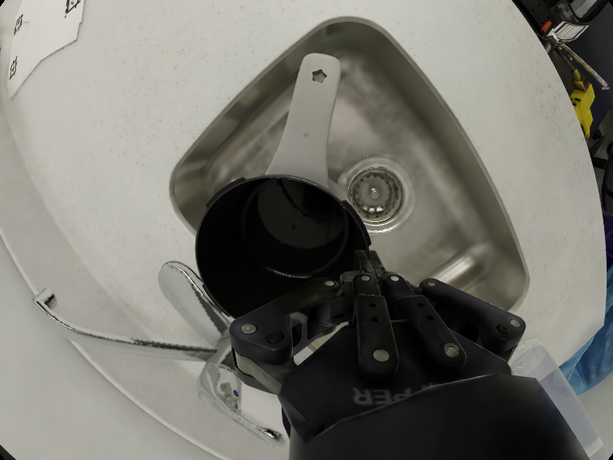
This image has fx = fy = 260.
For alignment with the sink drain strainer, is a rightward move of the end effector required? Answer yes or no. yes
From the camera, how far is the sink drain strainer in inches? 15.5 in
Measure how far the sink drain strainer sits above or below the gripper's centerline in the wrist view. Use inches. 0.4 in up
